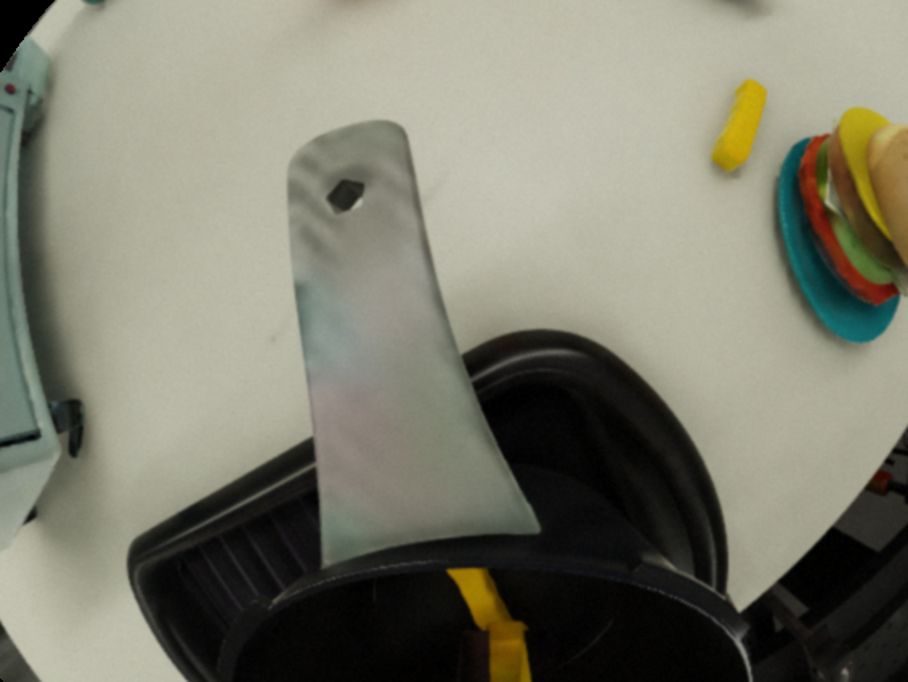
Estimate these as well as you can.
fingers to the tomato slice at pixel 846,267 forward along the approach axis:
1 inch.
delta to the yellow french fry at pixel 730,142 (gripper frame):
Right 3 inches, up 6 inches, forward 1 inch.
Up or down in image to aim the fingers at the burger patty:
Up.
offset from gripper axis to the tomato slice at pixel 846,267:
Right 5 inches, up 5 inches.
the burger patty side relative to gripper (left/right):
Right.
